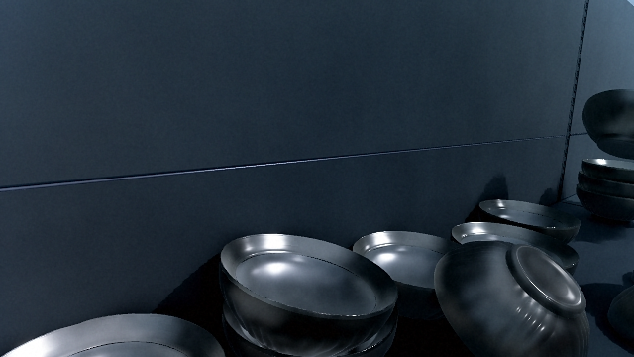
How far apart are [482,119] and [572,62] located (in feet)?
1.138

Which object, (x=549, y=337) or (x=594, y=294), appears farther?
(x=594, y=294)

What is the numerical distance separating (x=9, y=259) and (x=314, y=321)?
156 mm

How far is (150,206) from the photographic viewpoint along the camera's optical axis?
234 millimetres

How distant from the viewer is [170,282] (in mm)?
251

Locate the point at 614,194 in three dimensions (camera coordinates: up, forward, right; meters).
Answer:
(-0.026, 0.620, 0.481)

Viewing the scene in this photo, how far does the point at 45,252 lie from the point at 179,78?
0.395 feet

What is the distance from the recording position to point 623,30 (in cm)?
91.3

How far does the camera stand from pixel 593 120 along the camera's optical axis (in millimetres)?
491

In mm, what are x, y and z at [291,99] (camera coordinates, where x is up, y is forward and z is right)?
(60, 293, -19)

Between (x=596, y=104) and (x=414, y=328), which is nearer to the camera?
(x=414, y=328)

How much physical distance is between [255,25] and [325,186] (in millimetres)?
141

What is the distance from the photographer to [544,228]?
17.38 inches

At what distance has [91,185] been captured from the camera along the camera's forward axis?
211 mm

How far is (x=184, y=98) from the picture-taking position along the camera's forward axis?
0.238 metres

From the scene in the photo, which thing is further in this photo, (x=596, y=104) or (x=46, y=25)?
(x=596, y=104)

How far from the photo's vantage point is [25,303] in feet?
0.654

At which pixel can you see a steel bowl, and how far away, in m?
[289,282], 0.283 m
